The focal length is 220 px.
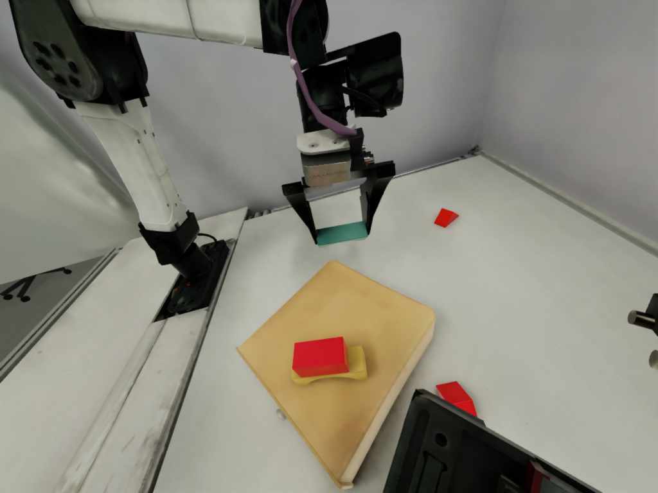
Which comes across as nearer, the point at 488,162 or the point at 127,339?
the point at 127,339

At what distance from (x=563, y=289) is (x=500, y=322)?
10.4 cm

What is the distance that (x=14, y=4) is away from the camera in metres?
0.200

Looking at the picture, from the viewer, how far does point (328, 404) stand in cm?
22.2

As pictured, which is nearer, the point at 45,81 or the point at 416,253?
the point at 45,81

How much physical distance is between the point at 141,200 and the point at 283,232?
0.289m

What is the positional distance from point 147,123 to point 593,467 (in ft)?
2.047

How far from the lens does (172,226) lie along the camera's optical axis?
0.389 m

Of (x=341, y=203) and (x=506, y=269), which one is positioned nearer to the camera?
(x=506, y=269)

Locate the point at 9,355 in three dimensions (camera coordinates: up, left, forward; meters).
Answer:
(-0.251, 0.732, 0.507)

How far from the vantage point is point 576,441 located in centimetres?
20.8

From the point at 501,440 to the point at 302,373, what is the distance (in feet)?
0.605

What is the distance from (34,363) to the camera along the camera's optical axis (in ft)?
1.489

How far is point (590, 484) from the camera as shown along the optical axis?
0.189 m

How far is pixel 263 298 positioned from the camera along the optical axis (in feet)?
1.422

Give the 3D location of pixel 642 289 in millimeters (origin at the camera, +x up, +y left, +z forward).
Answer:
(-55, -400, 283)

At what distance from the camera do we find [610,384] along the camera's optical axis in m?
0.229

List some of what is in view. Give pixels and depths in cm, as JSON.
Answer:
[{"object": "red rectangular block", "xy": [319, 356], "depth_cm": 20.9}, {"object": "yellow arch block", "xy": [358, 364], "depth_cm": 21.9}, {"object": "tan box", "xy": [350, 425], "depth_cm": 20.5}, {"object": "teal block", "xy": [354, 232], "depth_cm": 32.8}]
